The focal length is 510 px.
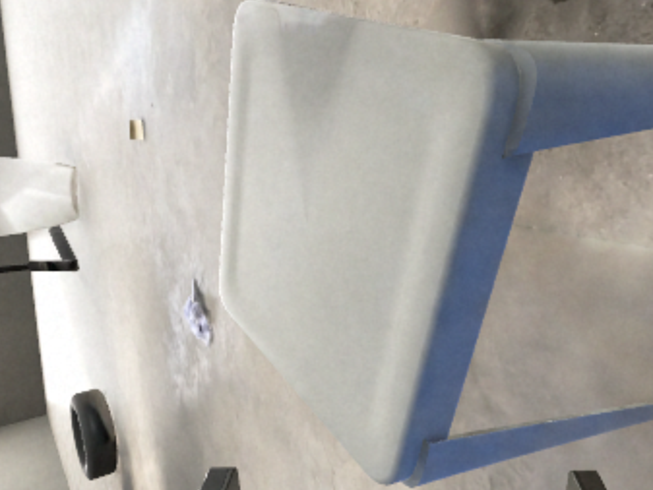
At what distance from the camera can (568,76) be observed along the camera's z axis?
0.278 meters

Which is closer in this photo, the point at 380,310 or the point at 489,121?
the point at 489,121

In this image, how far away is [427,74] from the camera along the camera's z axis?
30.7cm

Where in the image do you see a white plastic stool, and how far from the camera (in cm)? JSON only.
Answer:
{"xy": [340, 295], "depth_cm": 41.6}

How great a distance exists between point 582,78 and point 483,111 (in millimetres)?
65

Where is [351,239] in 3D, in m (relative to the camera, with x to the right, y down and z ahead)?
(0.020, -0.004, 0.394)

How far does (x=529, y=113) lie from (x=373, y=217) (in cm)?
13.3

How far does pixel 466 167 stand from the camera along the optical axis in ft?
0.945

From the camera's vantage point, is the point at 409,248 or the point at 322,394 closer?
the point at 409,248

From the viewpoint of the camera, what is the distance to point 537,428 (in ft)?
1.436

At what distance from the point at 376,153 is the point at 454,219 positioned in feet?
0.282

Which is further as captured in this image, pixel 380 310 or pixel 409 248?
pixel 380 310

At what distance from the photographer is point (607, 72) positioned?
289 mm

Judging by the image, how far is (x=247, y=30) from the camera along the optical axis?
49.0cm

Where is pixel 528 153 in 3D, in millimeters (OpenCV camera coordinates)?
(122, -55, 300)

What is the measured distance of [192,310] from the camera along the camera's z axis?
6.205 feet

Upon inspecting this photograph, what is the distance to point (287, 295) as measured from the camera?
48.9 centimetres

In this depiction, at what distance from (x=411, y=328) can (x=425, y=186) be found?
3.77 inches
